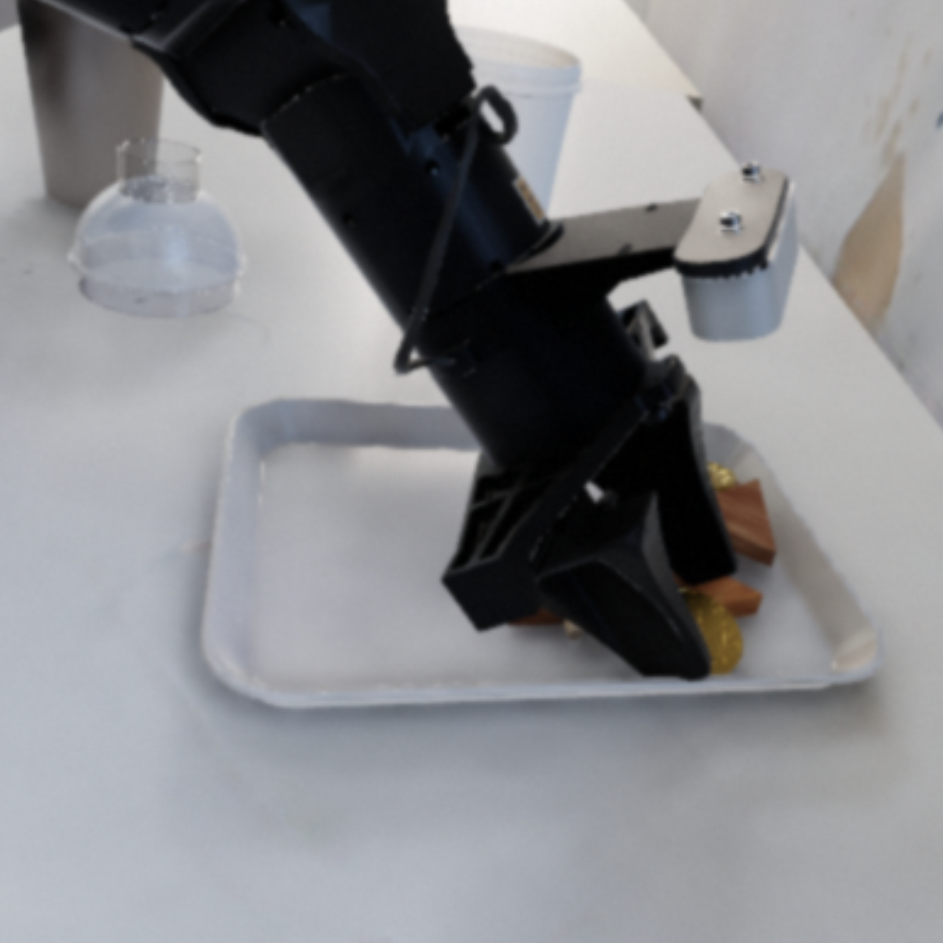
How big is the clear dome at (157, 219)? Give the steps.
Physical size ≈ 9.5 cm
Opposite edges: (157, 139), (157, 317)
Size in pixels = 317 - 139 = 178 px
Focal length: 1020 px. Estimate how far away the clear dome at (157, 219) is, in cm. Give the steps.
Depth = focal length * physical size / size in pixels = 1020 * 9.5 / 178 = 54.4 cm
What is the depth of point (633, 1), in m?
2.02
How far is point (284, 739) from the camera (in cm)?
30.3
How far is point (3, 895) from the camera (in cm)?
24.6
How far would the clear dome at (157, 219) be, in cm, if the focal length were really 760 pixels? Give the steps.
Depth = focal length * physical size / size in pixels = 760 * 9.5 / 178 = 40.6 cm
